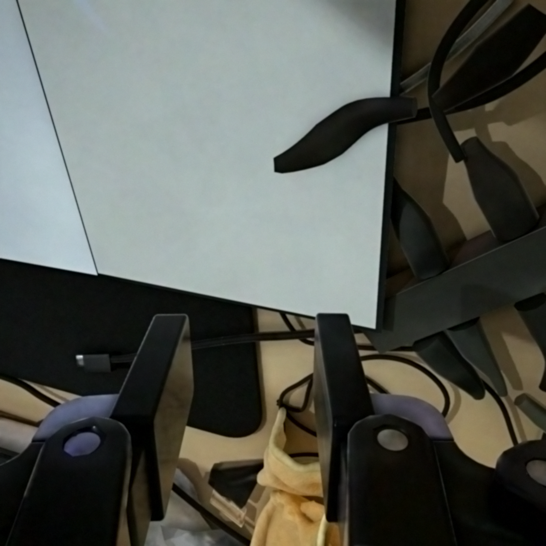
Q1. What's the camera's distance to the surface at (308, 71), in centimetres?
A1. 16.0 centimetres.

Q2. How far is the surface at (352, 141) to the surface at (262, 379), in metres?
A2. 0.156 metres.

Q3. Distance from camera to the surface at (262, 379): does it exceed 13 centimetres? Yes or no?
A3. Yes.

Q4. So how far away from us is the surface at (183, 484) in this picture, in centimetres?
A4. 36.6 centimetres.

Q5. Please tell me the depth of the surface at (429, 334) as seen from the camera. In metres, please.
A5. 0.204 metres.

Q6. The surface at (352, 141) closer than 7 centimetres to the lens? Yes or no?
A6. No.

